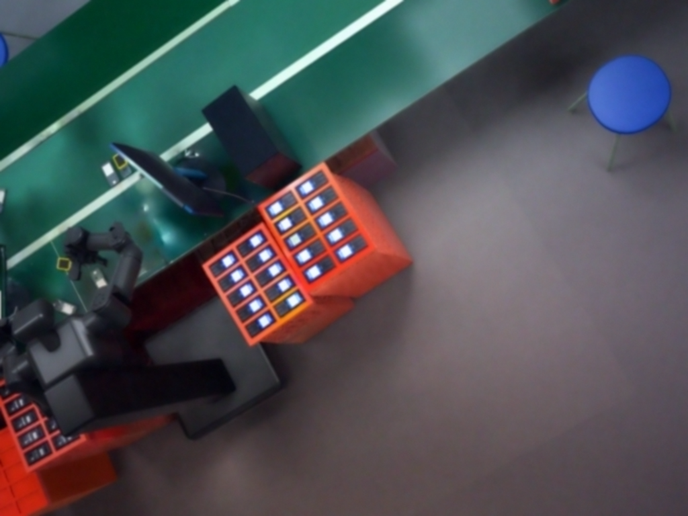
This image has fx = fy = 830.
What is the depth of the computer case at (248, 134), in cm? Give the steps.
Real size: about 44.3 cm
Edge pixels: (222, 94), (280, 183)
Apparent size = sqrt((280 - 222)^2 + (183 - 94)^2) = 106 px
Distance = focal length * real size / apparent size = 830 * 44.3 / 106 = 346.9 cm
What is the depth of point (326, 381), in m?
4.117
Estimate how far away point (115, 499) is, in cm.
436.5
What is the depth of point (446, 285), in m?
4.000
